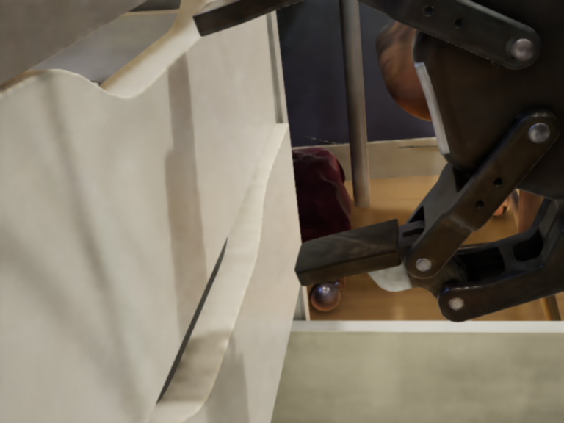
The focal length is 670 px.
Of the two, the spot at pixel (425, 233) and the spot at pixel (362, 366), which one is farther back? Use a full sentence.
In this photo, of the spot at pixel (425, 233) and the spot at pixel (362, 366), the more distant one is the spot at pixel (362, 366).

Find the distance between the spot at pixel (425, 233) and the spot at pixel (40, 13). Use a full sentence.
The distance of the spot at pixel (425, 233) from the spot at pixel (40, 13) is about 13.6cm.

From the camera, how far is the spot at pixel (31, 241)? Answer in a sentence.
The distance between the camera and the spot at pixel (31, 241) comes out to 12.7cm.

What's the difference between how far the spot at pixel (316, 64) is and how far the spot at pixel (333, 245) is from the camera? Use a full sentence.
The extra depth of the spot at pixel (316, 64) over the spot at pixel (333, 245) is 134.5cm.

